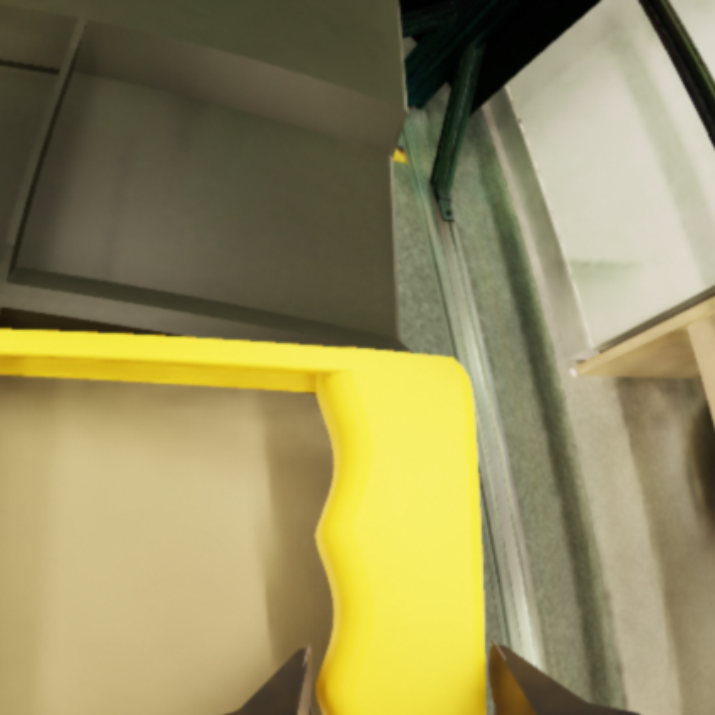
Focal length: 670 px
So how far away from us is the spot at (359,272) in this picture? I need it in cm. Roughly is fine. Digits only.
14

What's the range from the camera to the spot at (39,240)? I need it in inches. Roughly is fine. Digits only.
4

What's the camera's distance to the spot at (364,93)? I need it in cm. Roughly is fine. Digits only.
15

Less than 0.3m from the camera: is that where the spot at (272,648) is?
yep

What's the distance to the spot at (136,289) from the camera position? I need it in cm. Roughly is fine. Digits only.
12

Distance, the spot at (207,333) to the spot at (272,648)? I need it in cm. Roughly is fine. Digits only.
6

